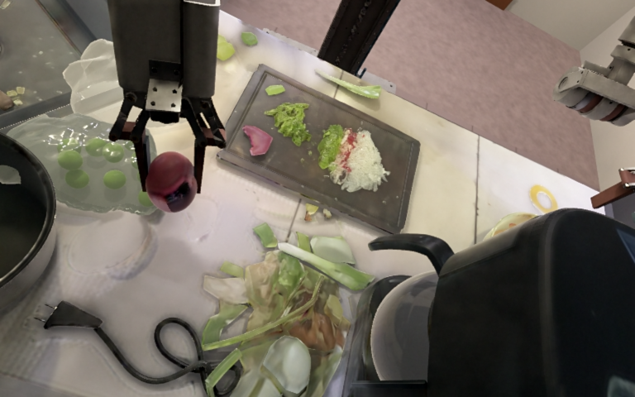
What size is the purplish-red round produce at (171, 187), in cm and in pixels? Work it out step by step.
Actual span ≈ 6.7 cm
Opposite edges: (171, 151), (171, 212)
Apparent span = 212 - 151 = 61 px
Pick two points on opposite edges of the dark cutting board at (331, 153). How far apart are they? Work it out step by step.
Actual span ≈ 32.2 cm
Opposite edges: (233, 109), (411, 189)
Apparent span = √((411 - 233)² + (189 - 109)²) = 195 px
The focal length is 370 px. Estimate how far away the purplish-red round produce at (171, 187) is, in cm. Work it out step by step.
Depth = focal length · actual span / apparent span = 370 · 6.7 / 61 = 40.6 cm
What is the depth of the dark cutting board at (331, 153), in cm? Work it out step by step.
Depth = focal length · actual span / apparent span = 370 · 32.2 / 195 = 61.1 cm
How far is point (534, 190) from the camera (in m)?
0.760
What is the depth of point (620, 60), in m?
0.648
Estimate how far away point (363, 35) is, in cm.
118.7
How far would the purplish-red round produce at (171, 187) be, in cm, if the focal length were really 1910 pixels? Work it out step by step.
Depth = focal length · actual span / apparent span = 1910 · 6.7 / 61 = 209.8 cm
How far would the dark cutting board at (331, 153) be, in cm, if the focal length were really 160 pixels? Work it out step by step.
Depth = focal length · actual span / apparent span = 160 · 32.2 / 195 = 26.4 cm
